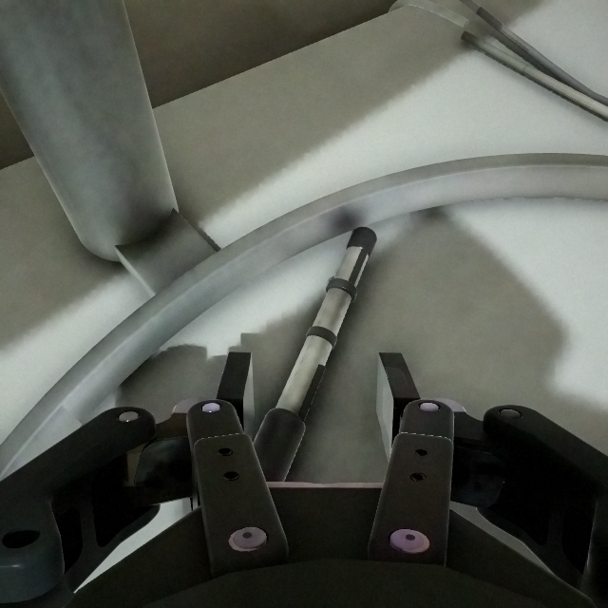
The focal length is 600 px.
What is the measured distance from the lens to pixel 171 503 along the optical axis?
193mm

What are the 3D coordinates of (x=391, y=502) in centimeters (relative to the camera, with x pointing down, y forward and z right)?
(3.4, 10.3, 1.5)

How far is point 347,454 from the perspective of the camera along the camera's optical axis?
0.20 meters

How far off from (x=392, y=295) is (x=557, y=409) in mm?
71

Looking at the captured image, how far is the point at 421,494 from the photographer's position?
10.5 centimetres

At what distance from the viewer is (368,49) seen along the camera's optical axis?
0.989ft

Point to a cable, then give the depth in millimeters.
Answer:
[486,15], 299 millimeters

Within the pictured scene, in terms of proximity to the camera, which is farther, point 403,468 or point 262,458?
point 262,458

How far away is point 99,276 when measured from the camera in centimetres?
23.4

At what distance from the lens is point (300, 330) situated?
22.4cm

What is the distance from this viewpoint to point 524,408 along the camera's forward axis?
14.4 centimetres

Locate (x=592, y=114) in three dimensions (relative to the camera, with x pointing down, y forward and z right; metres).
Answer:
(-0.089, 0.280, 0.135)

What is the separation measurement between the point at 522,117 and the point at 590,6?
97 mm

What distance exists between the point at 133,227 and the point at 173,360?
51 millimetres

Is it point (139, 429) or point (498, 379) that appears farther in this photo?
point (498, 379)

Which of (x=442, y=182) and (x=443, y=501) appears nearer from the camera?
(x=443, y=501)

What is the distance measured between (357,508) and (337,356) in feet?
0.36

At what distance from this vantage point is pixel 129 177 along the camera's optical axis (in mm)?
198
